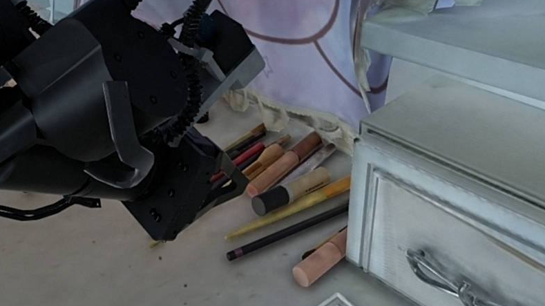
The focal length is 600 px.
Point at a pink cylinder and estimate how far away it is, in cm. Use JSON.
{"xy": [310, 269], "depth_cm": 45.1}
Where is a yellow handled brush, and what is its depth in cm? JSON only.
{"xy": [320, 196], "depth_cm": 53.5}
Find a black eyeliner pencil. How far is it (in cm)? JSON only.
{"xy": [311, 221], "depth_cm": 51.0}
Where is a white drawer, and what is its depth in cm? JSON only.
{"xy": [430, 244], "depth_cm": 39.9}
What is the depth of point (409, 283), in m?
0.430
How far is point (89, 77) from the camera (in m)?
0.284
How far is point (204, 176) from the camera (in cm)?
38.3
